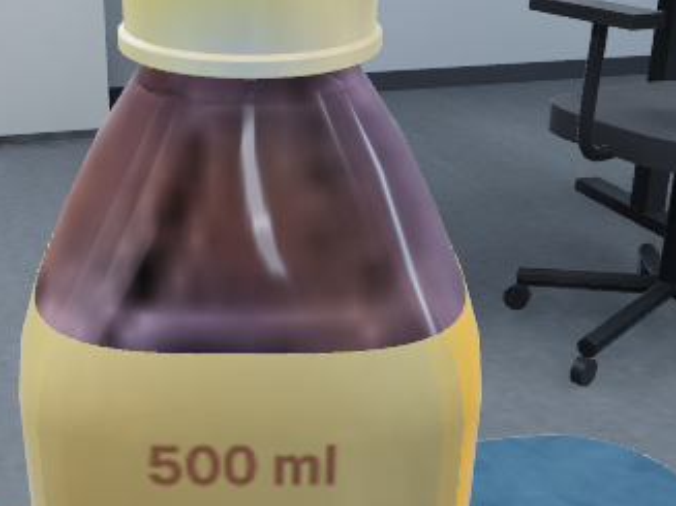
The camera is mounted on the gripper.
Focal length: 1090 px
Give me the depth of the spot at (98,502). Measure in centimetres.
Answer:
roughly 12.9 centimetres
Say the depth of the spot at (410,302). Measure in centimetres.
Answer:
roughly 12.8 centimetres
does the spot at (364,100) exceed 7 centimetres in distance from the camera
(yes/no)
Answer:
yes
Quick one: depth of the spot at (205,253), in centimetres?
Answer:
roughly 12.3 centimetres
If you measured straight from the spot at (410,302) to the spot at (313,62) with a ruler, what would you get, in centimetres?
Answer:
roughly 3.0 centimetres
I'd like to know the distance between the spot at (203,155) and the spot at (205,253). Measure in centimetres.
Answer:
roughly 1.1 centimetres
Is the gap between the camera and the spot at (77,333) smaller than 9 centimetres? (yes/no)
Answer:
no
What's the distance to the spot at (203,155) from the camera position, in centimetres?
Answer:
roughly 12.4 centimetres
